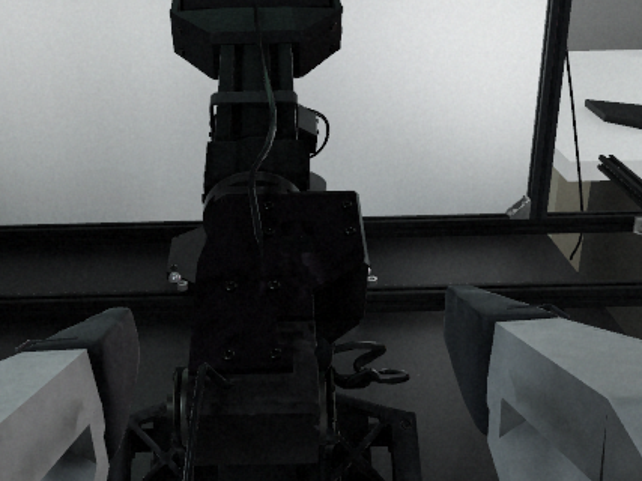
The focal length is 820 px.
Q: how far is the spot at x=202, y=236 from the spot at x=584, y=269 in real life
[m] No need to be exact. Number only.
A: 1.03
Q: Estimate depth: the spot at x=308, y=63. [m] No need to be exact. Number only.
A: 0.47
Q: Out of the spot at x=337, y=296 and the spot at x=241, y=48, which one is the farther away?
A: spot at x=241, y=48
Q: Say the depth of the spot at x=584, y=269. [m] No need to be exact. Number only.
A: 1.68
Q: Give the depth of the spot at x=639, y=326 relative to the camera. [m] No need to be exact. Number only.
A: 1.44
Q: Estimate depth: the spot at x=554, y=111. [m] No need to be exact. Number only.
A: 0.90
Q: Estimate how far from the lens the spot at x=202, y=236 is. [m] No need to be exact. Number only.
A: 0.89
